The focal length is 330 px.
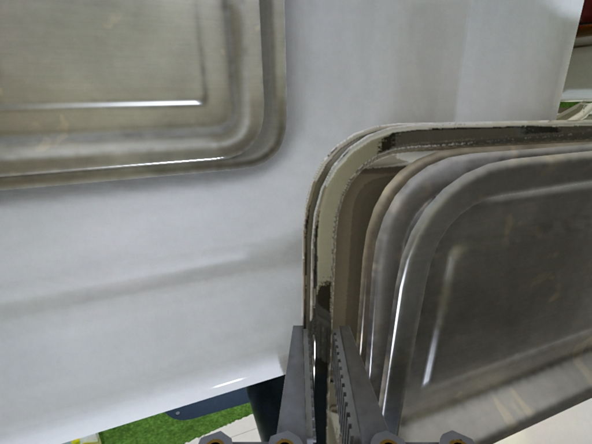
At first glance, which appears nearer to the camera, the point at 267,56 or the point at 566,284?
the point at 566,284

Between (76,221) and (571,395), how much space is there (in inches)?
14.54

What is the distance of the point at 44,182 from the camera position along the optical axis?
23.9 cm

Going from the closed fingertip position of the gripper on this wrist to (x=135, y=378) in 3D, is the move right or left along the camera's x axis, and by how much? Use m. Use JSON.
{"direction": "left", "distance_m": 0.101}

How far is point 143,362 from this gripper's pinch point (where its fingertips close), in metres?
0.108

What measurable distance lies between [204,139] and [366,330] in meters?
0.202

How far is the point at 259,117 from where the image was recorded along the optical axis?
10.90 inches

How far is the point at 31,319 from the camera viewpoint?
0.641 feet

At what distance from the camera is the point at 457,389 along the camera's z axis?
20.7cm

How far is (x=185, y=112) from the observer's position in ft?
0.897

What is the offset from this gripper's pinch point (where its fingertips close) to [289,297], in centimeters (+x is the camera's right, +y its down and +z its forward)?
(-1.7, -0.7, 7.9)

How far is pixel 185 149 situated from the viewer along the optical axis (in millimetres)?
264

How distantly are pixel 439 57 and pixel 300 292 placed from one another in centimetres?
20.1

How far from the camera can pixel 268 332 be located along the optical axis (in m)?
0.213

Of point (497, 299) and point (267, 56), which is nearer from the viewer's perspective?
point (497, 299)

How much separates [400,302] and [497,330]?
109 millimetres

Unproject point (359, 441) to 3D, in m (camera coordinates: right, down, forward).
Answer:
(0.020, 0.069, 0.103)

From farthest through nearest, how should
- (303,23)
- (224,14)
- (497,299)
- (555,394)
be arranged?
(303,23), (224,14), (555,394), (497,299)

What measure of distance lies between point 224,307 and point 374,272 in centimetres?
12.1

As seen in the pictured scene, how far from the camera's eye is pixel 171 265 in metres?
0.222

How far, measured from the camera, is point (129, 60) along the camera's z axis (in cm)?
24.7

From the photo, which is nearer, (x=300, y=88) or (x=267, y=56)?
(x=267, y=56)

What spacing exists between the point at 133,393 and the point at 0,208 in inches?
6.78

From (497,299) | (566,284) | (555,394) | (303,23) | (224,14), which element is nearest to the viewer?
(497,299)

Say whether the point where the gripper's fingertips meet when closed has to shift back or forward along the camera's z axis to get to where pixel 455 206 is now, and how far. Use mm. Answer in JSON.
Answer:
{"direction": "back", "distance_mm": 35}

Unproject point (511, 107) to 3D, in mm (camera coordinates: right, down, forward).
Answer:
(151, -80, 229)

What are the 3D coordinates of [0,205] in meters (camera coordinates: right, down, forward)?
(-0.216, -0.012, 0.239)
